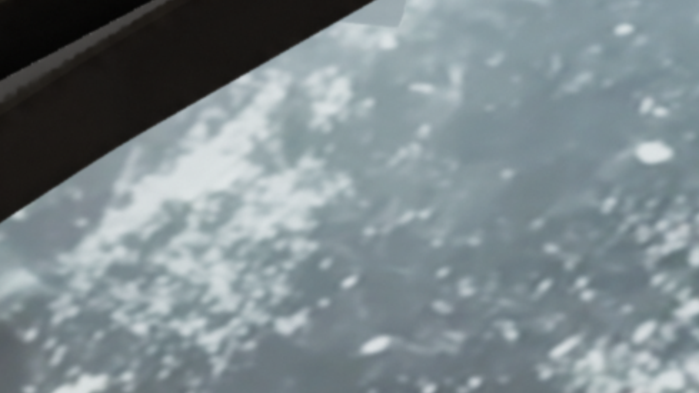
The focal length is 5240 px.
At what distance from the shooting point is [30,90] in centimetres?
51.7

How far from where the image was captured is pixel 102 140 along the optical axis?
1.703ft

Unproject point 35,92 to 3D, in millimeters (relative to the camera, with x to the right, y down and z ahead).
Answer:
(-31, -10, 516)

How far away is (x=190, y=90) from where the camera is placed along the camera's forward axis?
20.44 inches

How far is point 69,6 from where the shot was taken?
21.45 inches

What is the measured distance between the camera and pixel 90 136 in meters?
0.52

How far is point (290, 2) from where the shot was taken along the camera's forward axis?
0.52 m

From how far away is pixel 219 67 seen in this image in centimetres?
51.9

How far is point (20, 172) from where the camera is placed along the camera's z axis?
517 mm

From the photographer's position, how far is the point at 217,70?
0.52 meters
